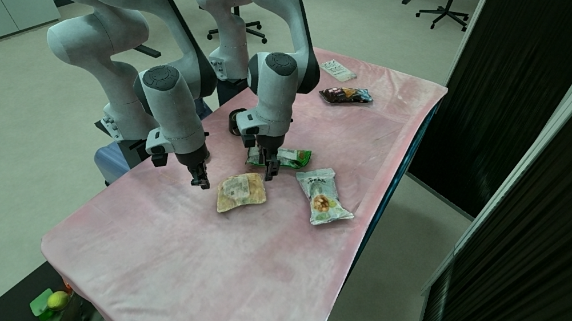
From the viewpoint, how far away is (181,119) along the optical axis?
0.623 metres

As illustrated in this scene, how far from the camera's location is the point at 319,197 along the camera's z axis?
850 millimetres

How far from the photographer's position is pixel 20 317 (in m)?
1.109

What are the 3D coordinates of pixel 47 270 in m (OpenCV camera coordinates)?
(-0.959, 0.445, 1.233)

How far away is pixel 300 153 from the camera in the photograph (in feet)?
3.227

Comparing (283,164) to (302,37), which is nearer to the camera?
(302,37)

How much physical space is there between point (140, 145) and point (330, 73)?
33.66 inches

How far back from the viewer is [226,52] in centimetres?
125.4

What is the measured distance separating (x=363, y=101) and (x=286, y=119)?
23.91 inches

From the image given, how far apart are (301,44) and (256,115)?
214mm

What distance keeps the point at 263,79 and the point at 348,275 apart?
0.502 m

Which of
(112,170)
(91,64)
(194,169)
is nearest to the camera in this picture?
(194,169)

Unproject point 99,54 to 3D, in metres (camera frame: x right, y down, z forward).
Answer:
(-0.499, -0.283, 0.815)

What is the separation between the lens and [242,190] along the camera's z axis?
86.6 cm

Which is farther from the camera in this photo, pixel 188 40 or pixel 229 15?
pixel 229 15

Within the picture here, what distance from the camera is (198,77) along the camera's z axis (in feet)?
2.245

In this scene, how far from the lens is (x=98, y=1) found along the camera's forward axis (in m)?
0.745
